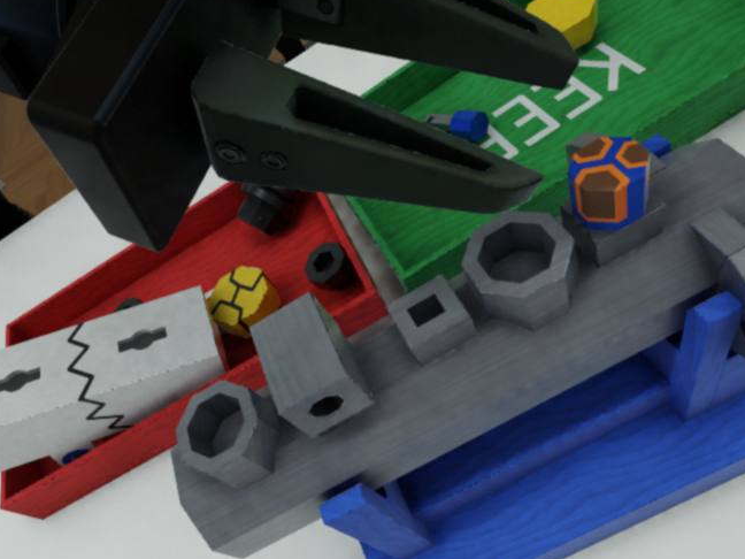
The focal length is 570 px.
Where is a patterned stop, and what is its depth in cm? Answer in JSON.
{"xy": [622, 185], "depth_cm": 12.7}
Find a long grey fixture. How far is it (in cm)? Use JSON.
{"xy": [692, 247], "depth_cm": 14.6}
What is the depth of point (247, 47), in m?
0.149
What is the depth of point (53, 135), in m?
0.105
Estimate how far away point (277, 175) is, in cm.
13.2
